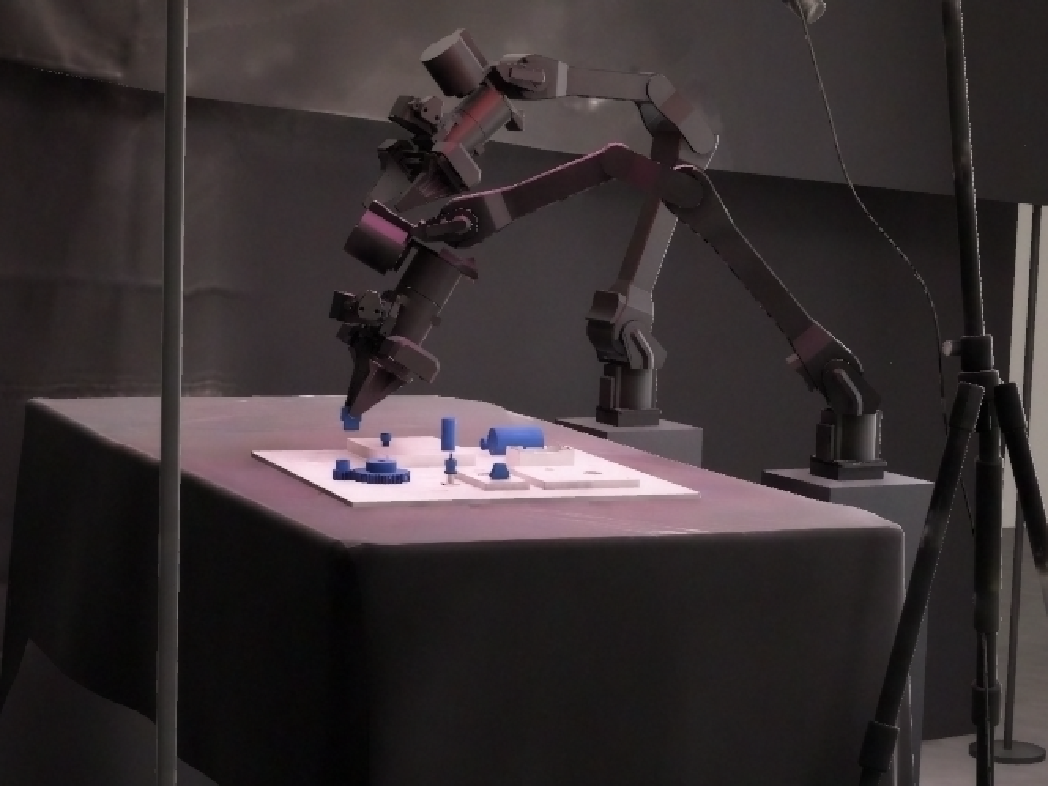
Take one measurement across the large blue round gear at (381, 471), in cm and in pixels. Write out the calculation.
Physical span ≈ 6.1 cm
Endpoints: (351, 471), (409, 471)
Span in the image = 409 − 351 = 58 px
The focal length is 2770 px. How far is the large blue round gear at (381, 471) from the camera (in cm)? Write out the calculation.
Distance = focal length × physical span / span in the image = 2770 × 6.1 / 58 = 291.3 cm
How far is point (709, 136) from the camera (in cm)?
353.6
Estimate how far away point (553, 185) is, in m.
3.087
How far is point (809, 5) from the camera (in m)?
2.806
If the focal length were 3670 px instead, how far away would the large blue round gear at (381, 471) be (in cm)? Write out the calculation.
Distance = focal length × physical span / span in the image = 3670 × 6.1 / 58 = 386.0 cm
